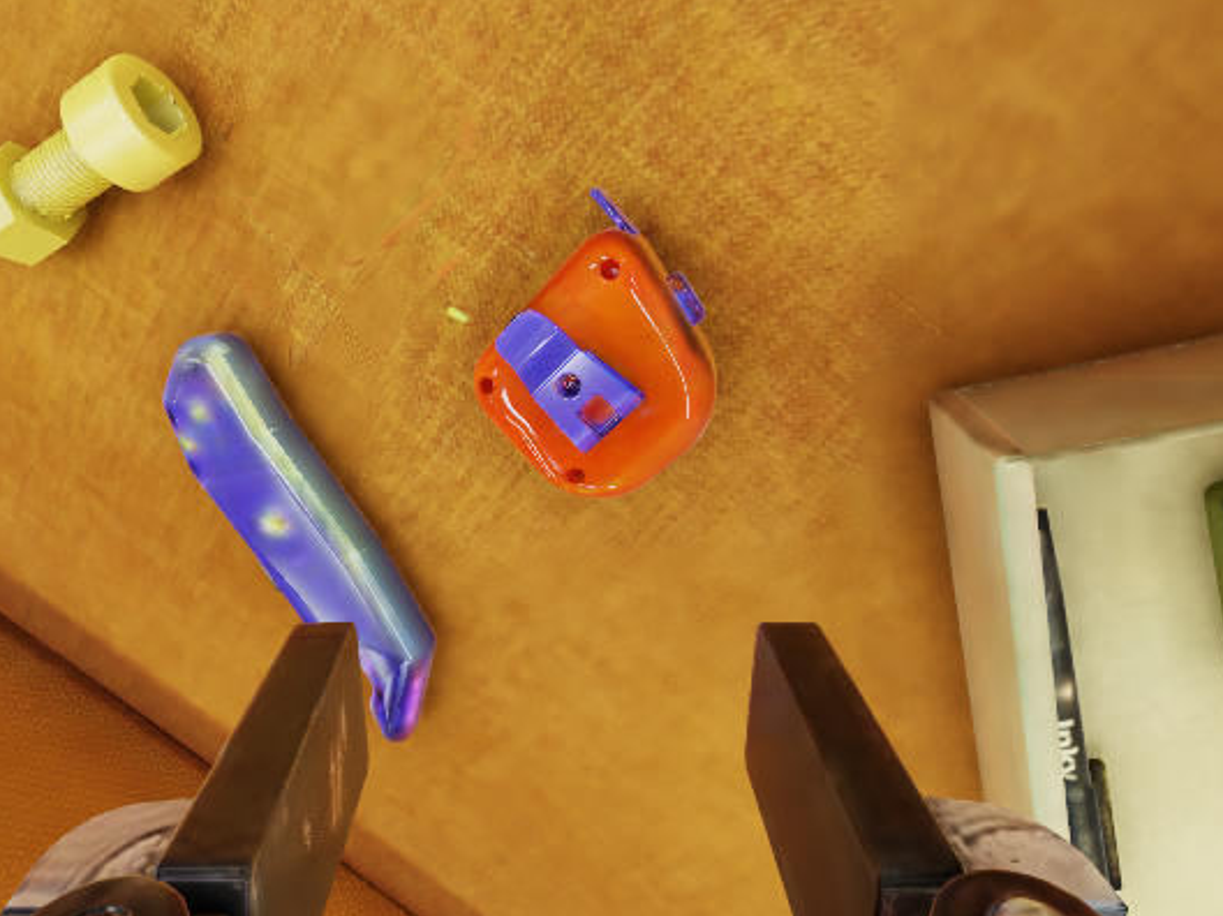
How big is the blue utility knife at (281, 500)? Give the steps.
Physical size ≈ 13.2 cm
Edge pixels: (178, 347), (422, 707)
Size in pixels = √((422 − 178)² + (707 − 347)²) = 435 px
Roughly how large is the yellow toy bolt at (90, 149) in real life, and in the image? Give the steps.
Physical size ≈ 5.3 cm
Edge pixels: (18, 197), (179, 90)
Size in pixels = √((179 − 18)² + (197 − 90)²) = 193 px
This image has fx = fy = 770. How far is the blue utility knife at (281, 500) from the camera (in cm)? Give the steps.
Distance = focal length × physical size / size in pixels = 770 × 13.2 / 435 = 23.4 cm
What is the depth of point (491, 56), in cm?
19.2
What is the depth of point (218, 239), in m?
0.22
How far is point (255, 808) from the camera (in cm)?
6.3
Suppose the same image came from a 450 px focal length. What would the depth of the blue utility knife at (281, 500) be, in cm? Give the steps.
Distance = focal length × physical size / size in pixels = 450 × 13.2 / 435 = 13.7 cm
